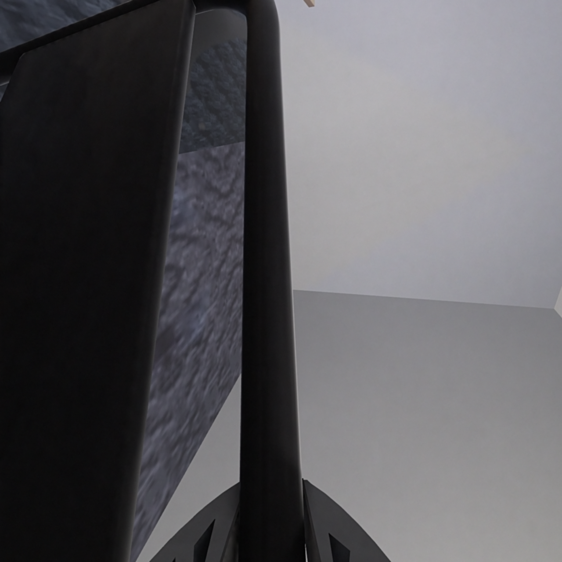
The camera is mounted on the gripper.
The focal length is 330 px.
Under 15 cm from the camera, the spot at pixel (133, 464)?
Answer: Yes
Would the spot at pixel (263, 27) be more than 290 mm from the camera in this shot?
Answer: No
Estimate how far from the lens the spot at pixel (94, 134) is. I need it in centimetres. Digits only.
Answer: 16.4
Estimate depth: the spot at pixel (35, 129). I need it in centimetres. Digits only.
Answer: 18.2
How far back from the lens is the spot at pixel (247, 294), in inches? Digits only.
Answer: 4.1
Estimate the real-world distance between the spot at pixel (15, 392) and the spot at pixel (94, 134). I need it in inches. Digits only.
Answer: 4.8
